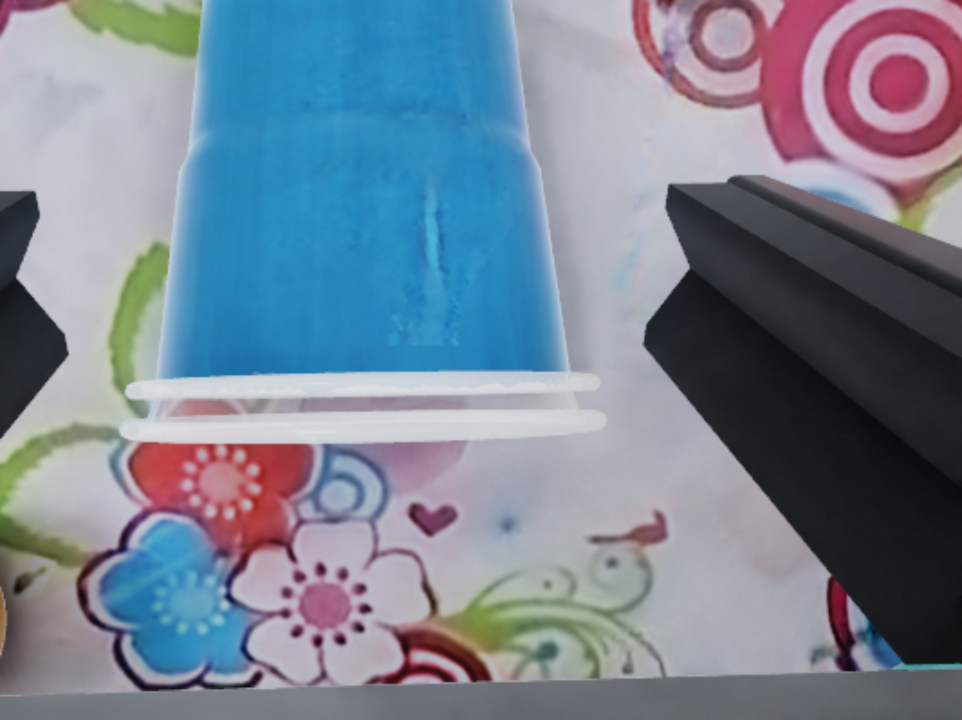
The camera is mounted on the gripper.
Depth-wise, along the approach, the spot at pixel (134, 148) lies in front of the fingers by 2.4 inches.
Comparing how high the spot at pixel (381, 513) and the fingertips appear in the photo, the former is lower.
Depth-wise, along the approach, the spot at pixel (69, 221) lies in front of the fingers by 2.2 inches.
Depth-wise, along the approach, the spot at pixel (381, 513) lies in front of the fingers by 1.4 inches.
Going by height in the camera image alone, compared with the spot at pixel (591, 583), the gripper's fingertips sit higher.
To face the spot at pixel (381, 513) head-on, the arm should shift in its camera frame down.
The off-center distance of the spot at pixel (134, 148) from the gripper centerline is 1.8 inches to the left.
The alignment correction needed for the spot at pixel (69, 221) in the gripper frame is 2.4 inches to the left and 0.5 inches down.
